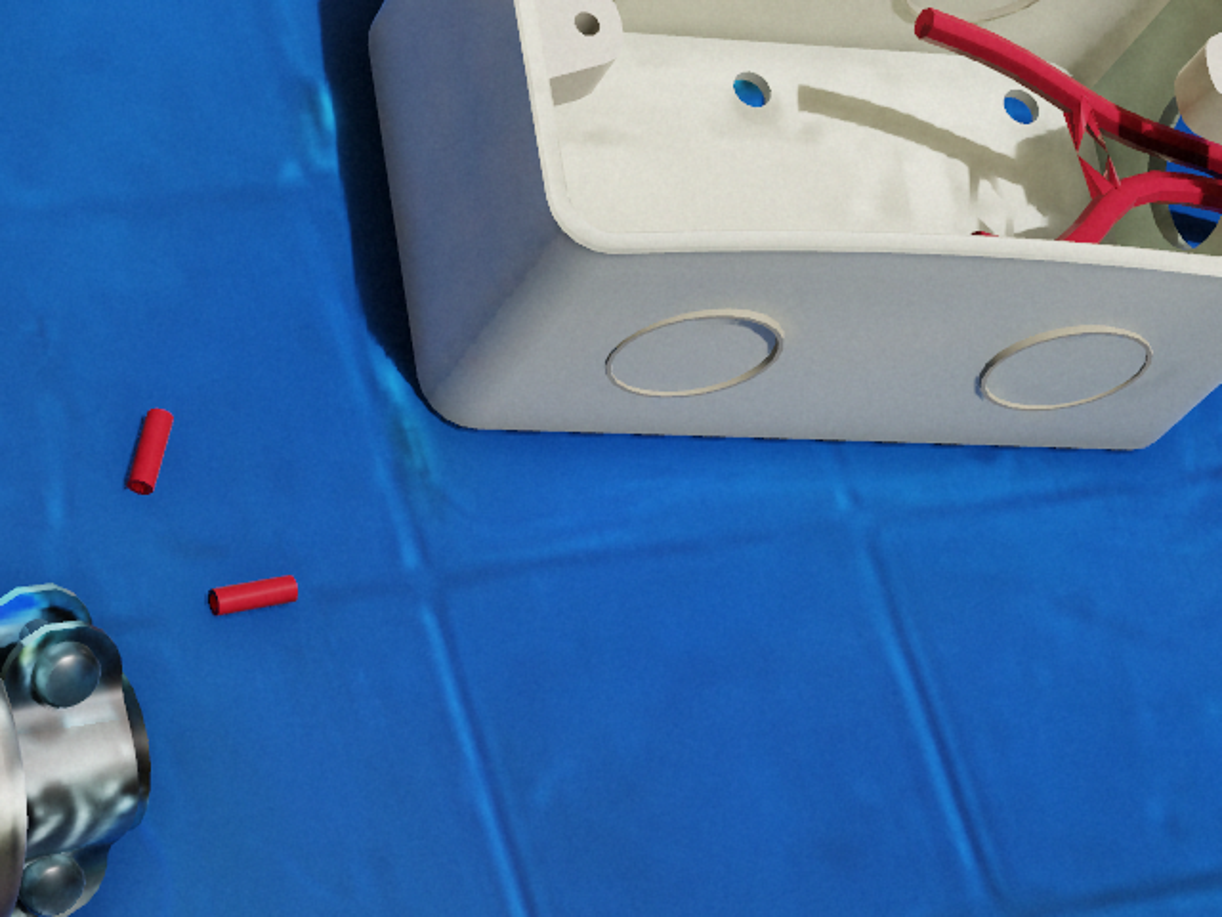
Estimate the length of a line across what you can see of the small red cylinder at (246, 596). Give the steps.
Actual span ≈ 1.0 cm
Endpoints: (208, 603), (297, 587)
Span in pixels = √((297 - 208)² + (603 - 587)²) = 90 px
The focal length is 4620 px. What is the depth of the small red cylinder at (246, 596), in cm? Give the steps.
Distance from the camera = focal length × actual span / span in pixels = 4620 × 1.0 / 90 = 51.3 cm
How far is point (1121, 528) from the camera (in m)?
0.56
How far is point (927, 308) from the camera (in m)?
0.53
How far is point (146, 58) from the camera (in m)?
0.54
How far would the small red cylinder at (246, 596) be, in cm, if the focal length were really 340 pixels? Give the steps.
Distance from the camera = focal length × actual span / span in pixels = 340 × 1.0 / 90 = 3.8 cm
